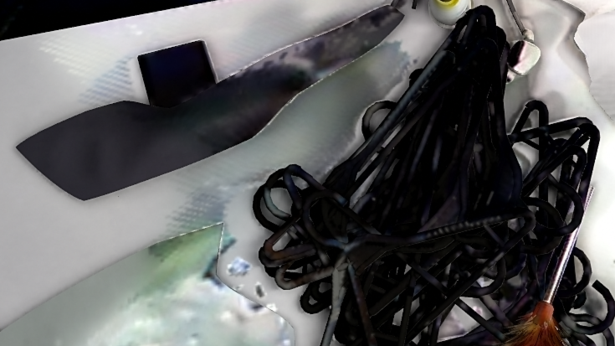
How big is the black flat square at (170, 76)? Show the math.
True size ~ 10.2 cm
Edges: (143, 84), (213, 65)
Apparent size = sqrt((213 - 143)**2 + (84 - 65)**2) = 73 px
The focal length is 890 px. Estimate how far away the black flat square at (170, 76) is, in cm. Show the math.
Depth = focal length * true size / apparent size = 890 * 10.2 / 73 = 124.4 cm
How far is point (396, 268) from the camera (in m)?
1.201
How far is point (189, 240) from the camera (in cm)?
123.2
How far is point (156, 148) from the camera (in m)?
1.206
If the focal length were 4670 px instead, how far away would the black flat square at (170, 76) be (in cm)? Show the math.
Depth = focal length * true size / apparent size = 4670 * 10.2 / 73 = 652.5 cm
